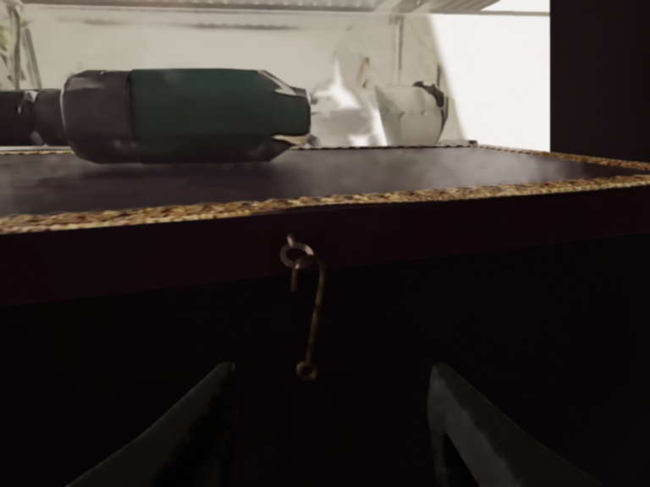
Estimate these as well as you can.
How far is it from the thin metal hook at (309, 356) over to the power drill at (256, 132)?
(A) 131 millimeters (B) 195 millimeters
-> (B) 195 millimeters
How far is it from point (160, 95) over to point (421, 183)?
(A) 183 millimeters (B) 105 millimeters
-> (A) 183 millimeters
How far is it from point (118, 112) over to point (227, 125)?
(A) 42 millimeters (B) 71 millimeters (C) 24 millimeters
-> (B) 71 millimeters
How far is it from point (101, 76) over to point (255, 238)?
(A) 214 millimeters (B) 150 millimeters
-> (A) 214 millimeters
